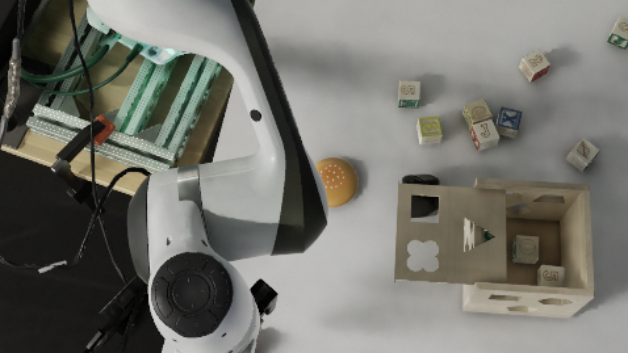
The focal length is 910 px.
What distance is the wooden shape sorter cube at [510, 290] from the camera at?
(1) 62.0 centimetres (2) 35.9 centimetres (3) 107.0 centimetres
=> 3
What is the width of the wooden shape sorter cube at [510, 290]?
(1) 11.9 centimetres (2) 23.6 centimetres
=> 2
